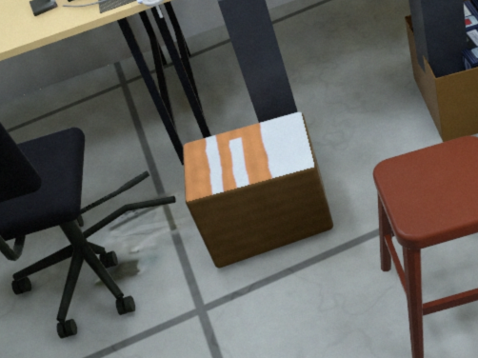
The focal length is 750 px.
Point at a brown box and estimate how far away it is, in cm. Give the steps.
Pixel: (251, 172)
Edge pixels: (188, 209), (320, 172)
Size in pixels = √((320 − 188)² + (209 − 172)²) = 137 px
True size ≈ 42.1 cm
Distance from the camera = focal length × true size ÷ size in pixels = 750 × 42.1 ÷ 137 = 230.5 cm
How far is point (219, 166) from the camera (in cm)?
237.1
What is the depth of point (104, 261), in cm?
261.7
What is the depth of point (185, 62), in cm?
322.1
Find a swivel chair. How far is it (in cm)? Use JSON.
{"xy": [35, 180], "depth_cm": 198.5}
